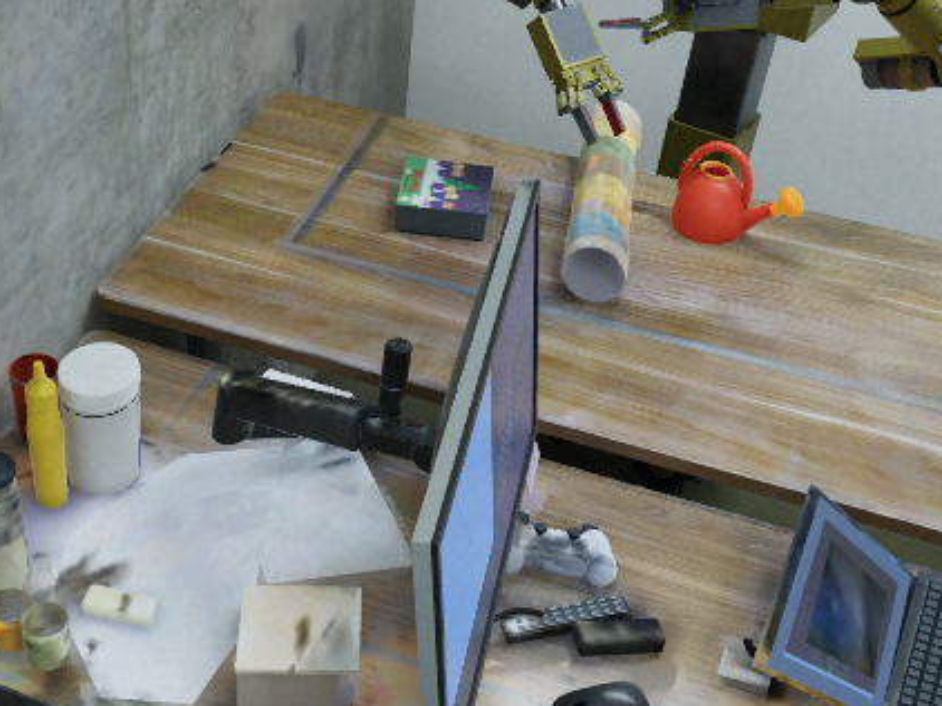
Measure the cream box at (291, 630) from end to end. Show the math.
Real span ~ 14.0 cm
Endpoints: (239, 630), (359, 630)
Span in the image = 359 - 239 = 120 px
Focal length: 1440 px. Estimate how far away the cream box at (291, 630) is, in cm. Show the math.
Depth = focal length * real span / span in the image = 1440 * 14.0 / 120 = 168.0 cm
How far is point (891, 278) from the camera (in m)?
2.31
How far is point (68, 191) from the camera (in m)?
2.09
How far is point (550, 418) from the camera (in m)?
2.04
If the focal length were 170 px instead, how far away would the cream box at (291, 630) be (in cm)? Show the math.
Depth = focal length * real span / span in the image = 170 * 14.0 / 120 = 19.8 cm
